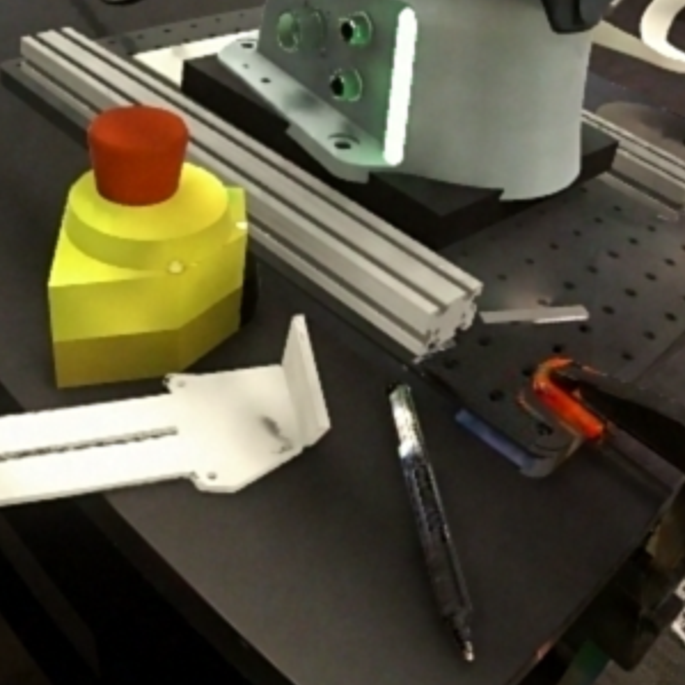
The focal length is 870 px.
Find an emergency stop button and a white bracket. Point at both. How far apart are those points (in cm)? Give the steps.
Emergency stop button: at (193, 289), depth ≈ 34.2 cm
White bracket: at (285, 413), depth ≈ 34.7 cm
Difference in the image plane ≈ 6.1 cm
Depth difference = 34.7 − 34.2 = 0.5 cm
Total distance = √(difference in the image plane² + depth difference²) = √(6.1² + 0.5²) = 6.1 cm
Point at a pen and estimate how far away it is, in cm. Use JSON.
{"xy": [441, 539], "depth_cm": 30.1}
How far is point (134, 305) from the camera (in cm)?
33.0
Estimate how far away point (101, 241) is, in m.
0.323
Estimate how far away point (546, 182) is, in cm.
43.6
